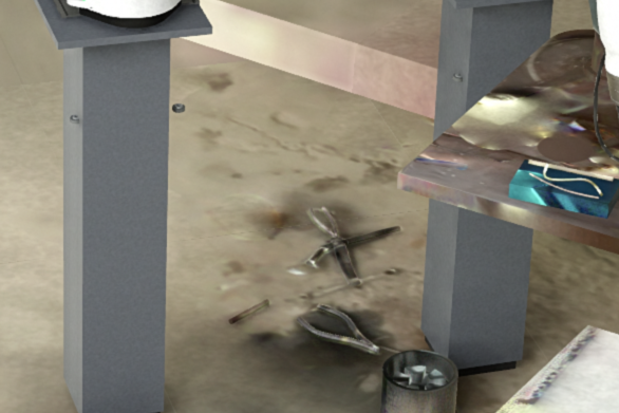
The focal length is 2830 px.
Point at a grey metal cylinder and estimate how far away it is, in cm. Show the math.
Position in the image: (418, 396)
Edge pixels: (381, 392), (456, 398)
Apparent span = sqrt((456 - 381)**2 + (398 - 392)**2) = 75 px
Actual span ~ 12.0 cm
Depth = focal length * actual span / apparent span = 2830 * 12.0 / 75 = 452.8 cm
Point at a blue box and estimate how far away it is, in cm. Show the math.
Position in the image: (571, 202)
Edge pixels: (513, 177), (617, 199)
Apparent span = sqrt((617 - 513)**2 + (199 - 177)**2) = 106 px
Actual span ~ 14.3 cm
Depth = focal length * actual span / apparent span = 2830 * 14.3 / 106 = 381.8 cm
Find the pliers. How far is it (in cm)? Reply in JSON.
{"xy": [366, 344], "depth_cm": 474.9}
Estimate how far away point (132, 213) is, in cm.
433.1
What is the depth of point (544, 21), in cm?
440.6
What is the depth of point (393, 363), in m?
4.564
